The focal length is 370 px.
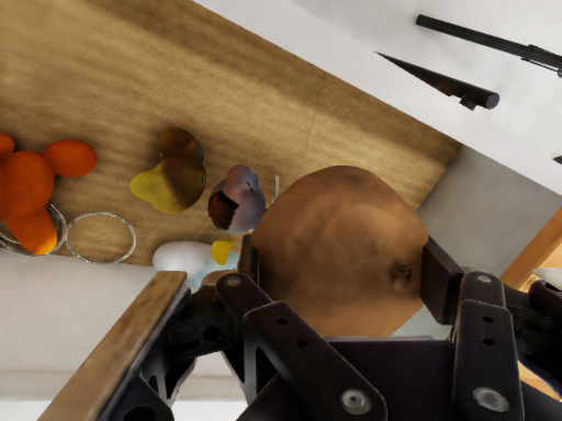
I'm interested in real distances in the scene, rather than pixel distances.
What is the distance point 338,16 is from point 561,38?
54.4 cm

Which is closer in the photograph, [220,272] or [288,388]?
[288,388]

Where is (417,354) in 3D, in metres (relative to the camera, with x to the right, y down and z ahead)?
(0.033, 0.035, 0.089)

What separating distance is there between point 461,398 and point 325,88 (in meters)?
0.168

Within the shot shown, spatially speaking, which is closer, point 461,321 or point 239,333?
point 461,321

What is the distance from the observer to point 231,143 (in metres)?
0.205

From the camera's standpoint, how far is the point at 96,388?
71 millimetres

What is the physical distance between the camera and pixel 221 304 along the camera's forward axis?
0.114 m

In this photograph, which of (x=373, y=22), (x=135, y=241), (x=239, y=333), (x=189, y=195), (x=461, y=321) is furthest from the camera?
(x=373, y=22)

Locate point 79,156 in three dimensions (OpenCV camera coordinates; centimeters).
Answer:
(-9.6, -2.6, 17.7)

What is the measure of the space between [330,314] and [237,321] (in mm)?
57

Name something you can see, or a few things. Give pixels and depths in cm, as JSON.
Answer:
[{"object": "black tripod stand", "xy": [430, 23], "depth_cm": 67.6}, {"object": "silver wire ring", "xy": [48, 206], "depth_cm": 19.2}, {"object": "orange plush toy", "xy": [32, 182], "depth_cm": 16.5}]

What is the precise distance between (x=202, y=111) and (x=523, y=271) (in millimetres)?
190

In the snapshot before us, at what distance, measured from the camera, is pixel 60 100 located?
0.553ft

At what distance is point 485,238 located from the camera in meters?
0.224

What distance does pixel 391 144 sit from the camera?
0.235 m

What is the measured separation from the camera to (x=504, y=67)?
0.813m

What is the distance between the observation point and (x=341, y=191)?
0.134 meters
